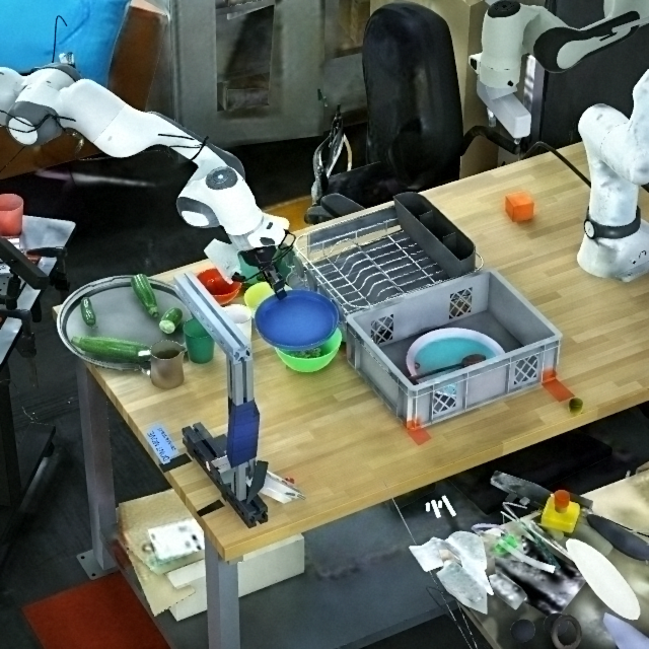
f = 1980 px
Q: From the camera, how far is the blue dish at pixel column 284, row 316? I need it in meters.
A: 4.34m
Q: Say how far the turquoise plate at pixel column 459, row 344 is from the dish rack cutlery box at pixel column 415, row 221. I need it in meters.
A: 0.35m
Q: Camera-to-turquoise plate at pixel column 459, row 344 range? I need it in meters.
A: 4.48m
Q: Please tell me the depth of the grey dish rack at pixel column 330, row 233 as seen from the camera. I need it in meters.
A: 4.69m
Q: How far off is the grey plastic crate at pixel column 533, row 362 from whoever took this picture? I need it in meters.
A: 4.36m
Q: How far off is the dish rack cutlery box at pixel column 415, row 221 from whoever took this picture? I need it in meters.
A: 4.65m
